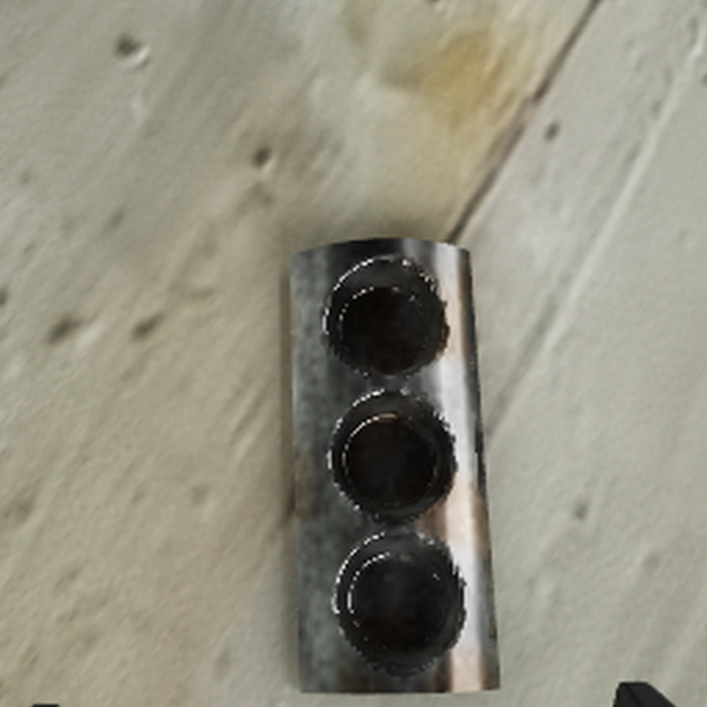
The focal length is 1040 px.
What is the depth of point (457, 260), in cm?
18.0
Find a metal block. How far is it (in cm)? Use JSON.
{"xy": [399, 537], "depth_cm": 16.5}
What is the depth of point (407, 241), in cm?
17.7
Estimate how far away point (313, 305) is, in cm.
17.8
